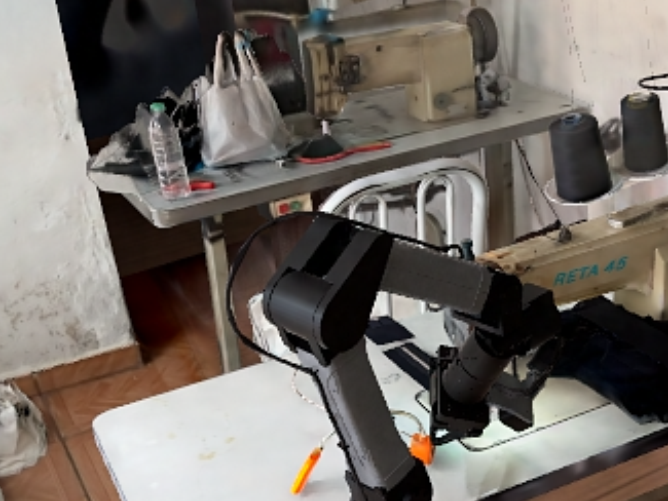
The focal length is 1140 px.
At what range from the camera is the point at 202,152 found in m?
2.703

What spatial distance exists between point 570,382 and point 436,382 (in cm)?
36.1

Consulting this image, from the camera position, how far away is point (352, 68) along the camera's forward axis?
2.715 metres

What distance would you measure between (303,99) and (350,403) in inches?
72.25

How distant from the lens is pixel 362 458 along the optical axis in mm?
1193

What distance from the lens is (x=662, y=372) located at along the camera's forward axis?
1.521 m

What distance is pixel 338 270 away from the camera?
108.6 cm

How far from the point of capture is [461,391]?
4.394 ft

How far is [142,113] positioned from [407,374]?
1.360 metres

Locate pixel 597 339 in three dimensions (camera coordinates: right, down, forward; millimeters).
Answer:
(380, 129, 1626)

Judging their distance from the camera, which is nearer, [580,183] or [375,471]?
[375,471]

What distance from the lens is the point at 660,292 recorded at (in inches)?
63.56

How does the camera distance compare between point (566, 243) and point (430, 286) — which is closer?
point (430, 286)

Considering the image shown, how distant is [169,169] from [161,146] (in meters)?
0.055

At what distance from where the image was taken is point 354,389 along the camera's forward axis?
45.16 inches

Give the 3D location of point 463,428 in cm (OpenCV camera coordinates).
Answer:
(15.5, 21.3, 135.5)

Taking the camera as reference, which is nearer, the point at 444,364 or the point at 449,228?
the point at 444,364

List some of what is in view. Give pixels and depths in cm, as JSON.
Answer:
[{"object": "white bag", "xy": [253, 128], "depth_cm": 269.6}, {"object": "white metal chair", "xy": [354, 187], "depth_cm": 217.0}]
